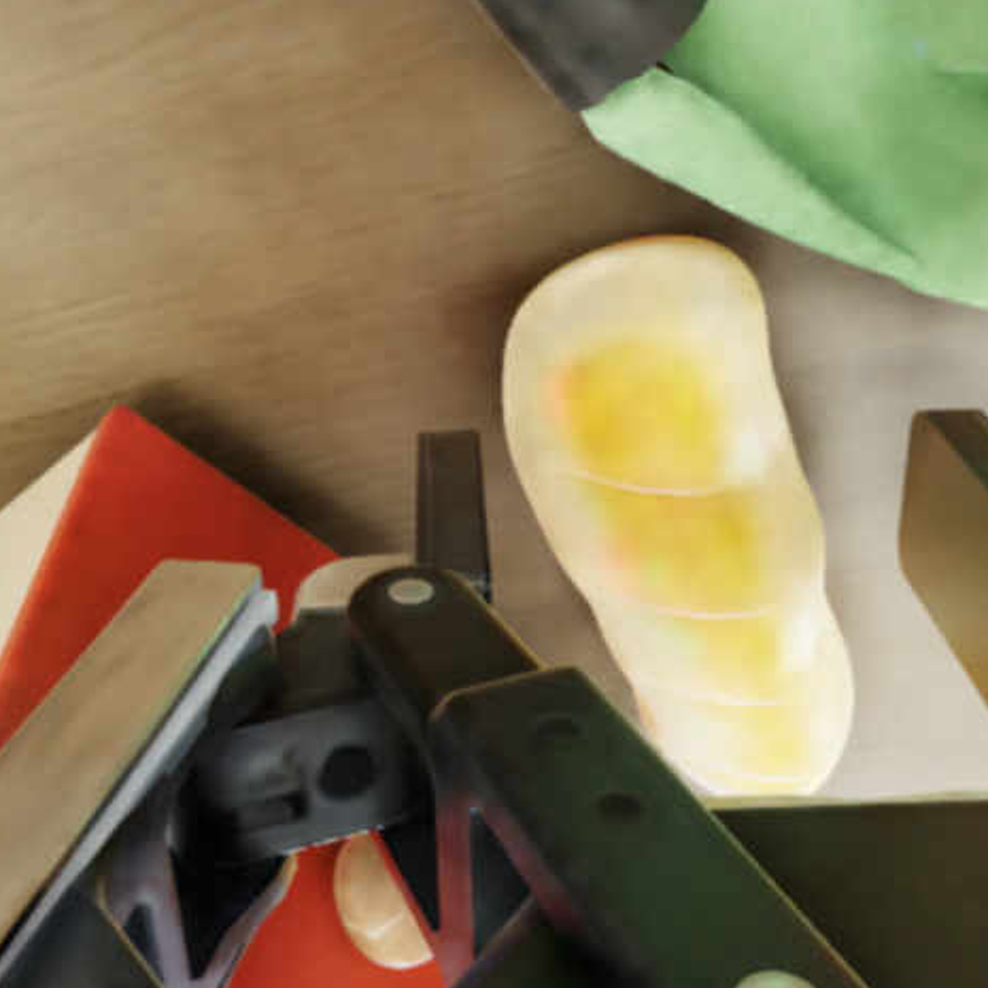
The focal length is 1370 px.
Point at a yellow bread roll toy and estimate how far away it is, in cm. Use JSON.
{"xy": [729, 602], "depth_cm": 17.2}
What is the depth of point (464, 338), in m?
0.177
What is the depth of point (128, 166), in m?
0.166
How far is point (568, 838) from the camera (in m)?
0.086
